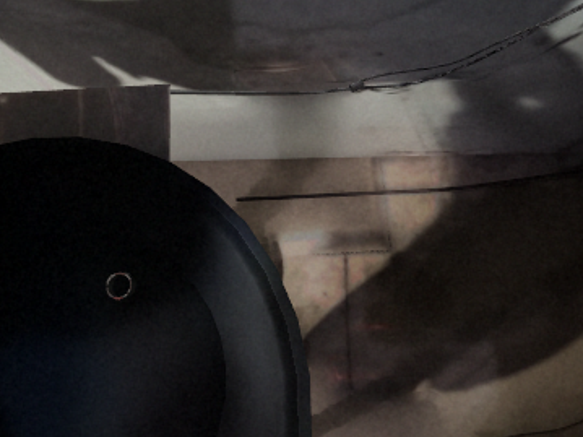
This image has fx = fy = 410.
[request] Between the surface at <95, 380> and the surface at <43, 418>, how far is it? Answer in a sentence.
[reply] The vector from the surface at <43, 418> to the surface at <95, 380> has a length of 1 inch.
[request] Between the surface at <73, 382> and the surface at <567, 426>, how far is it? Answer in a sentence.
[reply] The vector from the surface at <567, 426> to the surface at <73, 382> has a length of 61 inches.
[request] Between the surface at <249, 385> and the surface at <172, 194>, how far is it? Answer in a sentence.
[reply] The vector from the surface at <172, 194> to the surface at <249, 385> has a length of 3 inches.
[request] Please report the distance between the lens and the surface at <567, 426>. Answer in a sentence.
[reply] Looking through the camera, the surface at <567, 426> is about 51 inches away.
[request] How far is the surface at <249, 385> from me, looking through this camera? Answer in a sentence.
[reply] The surface at <249, 385> is at a depth of 6 inches.
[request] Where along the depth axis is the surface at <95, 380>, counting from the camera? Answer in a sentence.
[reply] Relative to the camera, the surface at <95, 380> sits at a depth of 7 inches.
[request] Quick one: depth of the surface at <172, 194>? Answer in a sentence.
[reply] The camera is separated from the surface at <172, 194> by 6 inches.
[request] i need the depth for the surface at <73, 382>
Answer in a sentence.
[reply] The surface at <73, 382> is at a depth of 7 inches.
